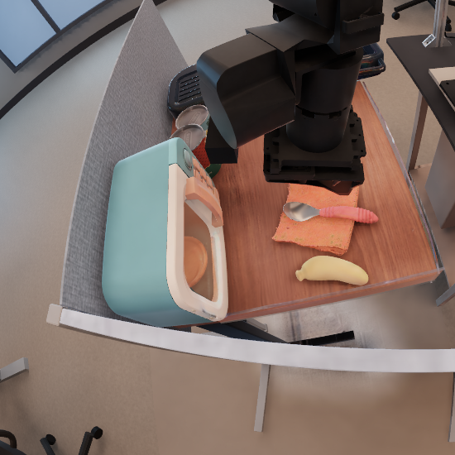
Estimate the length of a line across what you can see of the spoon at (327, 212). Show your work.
Real size ≈ 13.1 cm
Edges: (283, 211), (375, 214)
Apparent size = √((375 - 283)² + (214 - 211)²) = 92 px
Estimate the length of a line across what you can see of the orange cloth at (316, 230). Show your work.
Real size ≈ 10.5 cm
Edges: (279, 222), (350, 238)
Apparent size = √((350 - 279)² + (238 - 222)²) = 73 px
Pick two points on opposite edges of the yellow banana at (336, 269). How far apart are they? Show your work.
Real size ≈ 8.0 cm
Edges: (302, 267), (364, 271)
Apparent size = √((364 - 302)² + (271 - 267)²) = 62 px
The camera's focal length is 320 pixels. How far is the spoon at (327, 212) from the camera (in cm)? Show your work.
Depth = focal length · real size / apparent size = 320 · 13.1 / 92 = 45.6 cm
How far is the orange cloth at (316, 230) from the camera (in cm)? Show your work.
Depth = focal length · real size / apparent size = 320 · 10.5 / 73 = 46.0 cm
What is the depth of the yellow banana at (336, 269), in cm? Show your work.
Depth = focal length · real size / apparent size = 320 · 8.0 / 62 = 41.3 cm
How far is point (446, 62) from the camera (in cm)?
53.9
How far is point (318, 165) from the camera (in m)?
0.29
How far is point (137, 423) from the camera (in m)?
1.09
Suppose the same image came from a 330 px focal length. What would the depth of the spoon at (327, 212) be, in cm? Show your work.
Depth = focal length · real size / apparent size = 330 · 13.1 / 92 = 47.0 cm
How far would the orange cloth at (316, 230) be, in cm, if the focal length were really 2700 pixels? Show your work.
Depth = focal length · real size / apparent size = 2700 · 10.5 / 73 = 388.4 cm
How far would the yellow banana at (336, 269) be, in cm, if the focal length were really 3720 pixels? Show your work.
Depth = focal length · real size / apparent size = 3720 · 8.0 / 62 = 480.0 cm
